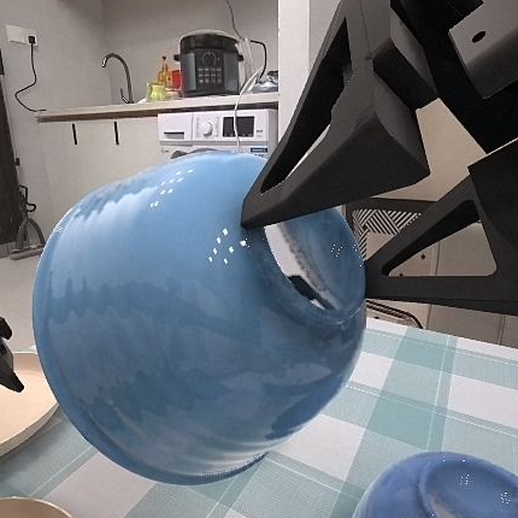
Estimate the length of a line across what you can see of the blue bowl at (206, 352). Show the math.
Physical size ≈ 13.4 cm
Edges: (105, 185), (294, 434)
Apparent size = sqrt((294 - 105)^2 + (434 - 185)^2) = 313 px
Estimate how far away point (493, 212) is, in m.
0.096
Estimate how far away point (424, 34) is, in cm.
11.0
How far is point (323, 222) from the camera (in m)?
0.183
